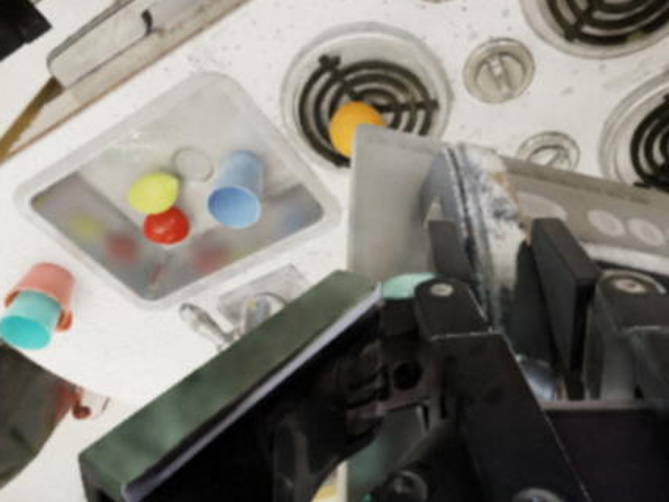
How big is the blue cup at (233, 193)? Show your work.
True size: about 7.4 cm
Edge pixels: (232, 226), (236, 150)
Size in the image = sqrt((236 - 232)^2 + (226 - 150)^2) = 76 px
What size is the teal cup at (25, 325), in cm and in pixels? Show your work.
True size: about 5.7 cm
Edge pixels: (18, 346), (38, 290)
Size in the image = sqrt((38 - 18)^2 + (346 - 290)^2) = 59 px
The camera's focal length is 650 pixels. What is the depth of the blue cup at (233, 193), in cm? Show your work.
Depth = focal length * true size / size in the image = 650 * 7.4 / 76 = 63.3 cm
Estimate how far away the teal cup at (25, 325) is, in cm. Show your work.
Depth = focal length * true size / size in the image = 650 * 5.7 / 59 = 62.8 cm
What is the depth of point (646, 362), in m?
0.093
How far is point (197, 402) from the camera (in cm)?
8.6
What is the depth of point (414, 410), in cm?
15.6
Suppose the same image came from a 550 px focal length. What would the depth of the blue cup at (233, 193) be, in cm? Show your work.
Depth = focal length * true size / size in the image = 550 * 7.4 / 76 = 53.6 cm
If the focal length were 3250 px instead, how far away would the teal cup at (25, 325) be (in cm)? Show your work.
Depth = focal length * true size / size in the image = 3250 * 5.7 / 59 = 314.0 cm
